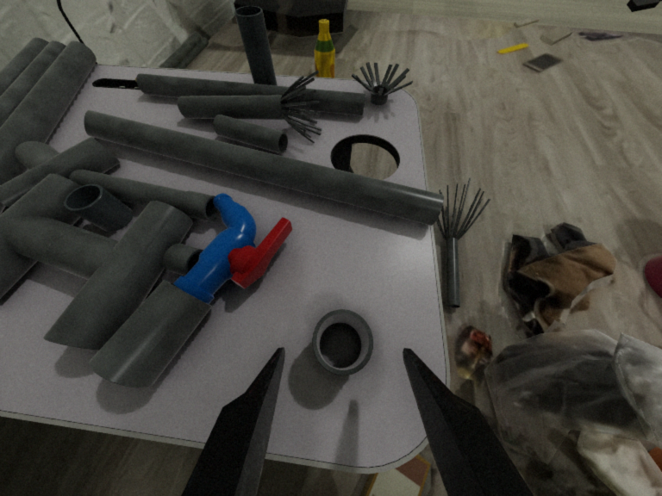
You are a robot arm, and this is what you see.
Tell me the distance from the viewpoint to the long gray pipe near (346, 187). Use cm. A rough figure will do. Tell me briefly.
Approximately 18 centimeters.
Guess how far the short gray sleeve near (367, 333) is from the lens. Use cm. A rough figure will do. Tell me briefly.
I'd estimate 12 centimeters.
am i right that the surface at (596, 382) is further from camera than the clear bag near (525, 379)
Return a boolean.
false
